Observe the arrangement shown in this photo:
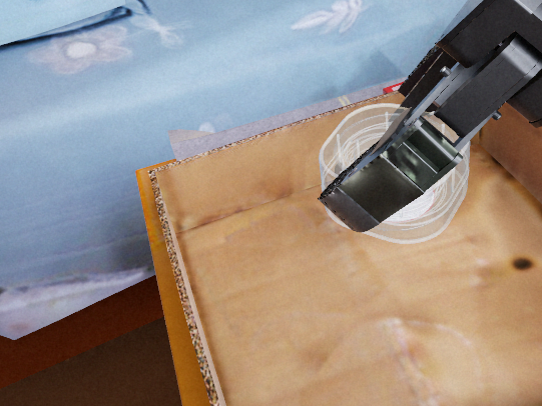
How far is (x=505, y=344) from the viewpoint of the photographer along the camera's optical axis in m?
0.409

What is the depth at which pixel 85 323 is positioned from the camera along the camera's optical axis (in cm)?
114.5

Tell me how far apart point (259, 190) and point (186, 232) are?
0.062m

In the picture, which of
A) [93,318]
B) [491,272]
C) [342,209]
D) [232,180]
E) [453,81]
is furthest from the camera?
[93,318]

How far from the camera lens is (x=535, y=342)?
40.8cm

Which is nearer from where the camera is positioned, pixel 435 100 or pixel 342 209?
pixel 435 100

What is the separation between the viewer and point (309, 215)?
50.6 centimetres

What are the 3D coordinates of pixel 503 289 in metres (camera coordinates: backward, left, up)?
(-0.438, -0.136, -0.051)

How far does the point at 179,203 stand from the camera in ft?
1.654

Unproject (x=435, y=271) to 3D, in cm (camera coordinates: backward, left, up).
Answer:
(-45.3, -10.0, -4.2)

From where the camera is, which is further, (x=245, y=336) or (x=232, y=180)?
(x=232, y=180)

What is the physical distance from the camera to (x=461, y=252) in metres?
0.463

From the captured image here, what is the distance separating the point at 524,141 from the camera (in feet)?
1.579

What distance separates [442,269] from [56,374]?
0.873m

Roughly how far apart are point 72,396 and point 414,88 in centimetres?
89.8

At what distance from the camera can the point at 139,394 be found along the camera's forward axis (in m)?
1.102

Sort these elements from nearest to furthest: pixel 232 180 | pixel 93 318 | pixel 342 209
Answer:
pixel 342 209 → pixel 232 180 → pixel 93 318

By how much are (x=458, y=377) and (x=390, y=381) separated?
1.39 inches

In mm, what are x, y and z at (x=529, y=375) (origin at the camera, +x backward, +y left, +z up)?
(-393, -134, -90)

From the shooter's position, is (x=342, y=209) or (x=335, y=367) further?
(x=335, y=367)

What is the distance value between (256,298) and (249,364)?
50mm

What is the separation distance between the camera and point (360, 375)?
40.6cm

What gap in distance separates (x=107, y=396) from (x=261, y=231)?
715 millimetres
